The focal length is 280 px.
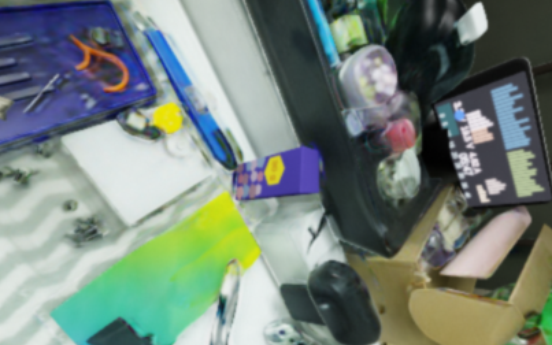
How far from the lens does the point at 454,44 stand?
244 mm

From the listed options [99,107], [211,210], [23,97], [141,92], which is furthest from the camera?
[211,210]

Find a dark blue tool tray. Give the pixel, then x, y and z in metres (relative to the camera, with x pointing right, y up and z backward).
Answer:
[22, 51], at (-0.150, 0.069, -0.174)

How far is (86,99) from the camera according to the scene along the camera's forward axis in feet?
0.627

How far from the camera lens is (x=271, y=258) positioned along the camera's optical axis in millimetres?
271

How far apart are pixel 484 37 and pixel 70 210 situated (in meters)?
0.456

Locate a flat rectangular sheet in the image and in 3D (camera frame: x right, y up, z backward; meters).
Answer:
(155,299), at (-0.090, -0.095, -0.198)

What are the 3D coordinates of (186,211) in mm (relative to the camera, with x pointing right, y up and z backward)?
(-74, -34, -228)

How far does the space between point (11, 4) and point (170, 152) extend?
0.121 m

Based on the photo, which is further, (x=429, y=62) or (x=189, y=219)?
(x=429, y=62)

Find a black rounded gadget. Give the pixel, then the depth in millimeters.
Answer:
[352,325], 201 millimeters

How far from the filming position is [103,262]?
184 mm

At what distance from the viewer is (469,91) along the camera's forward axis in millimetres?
263

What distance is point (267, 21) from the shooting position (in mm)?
219

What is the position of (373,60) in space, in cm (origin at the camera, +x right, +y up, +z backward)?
(6.1, 6.8, -18.5)

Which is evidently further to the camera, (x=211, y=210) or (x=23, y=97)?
(x=211, y=210)

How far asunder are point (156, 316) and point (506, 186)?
13.55 inches

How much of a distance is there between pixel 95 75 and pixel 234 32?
0.356 ft

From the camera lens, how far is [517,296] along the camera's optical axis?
197 mm

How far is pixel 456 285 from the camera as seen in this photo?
318 millimetres
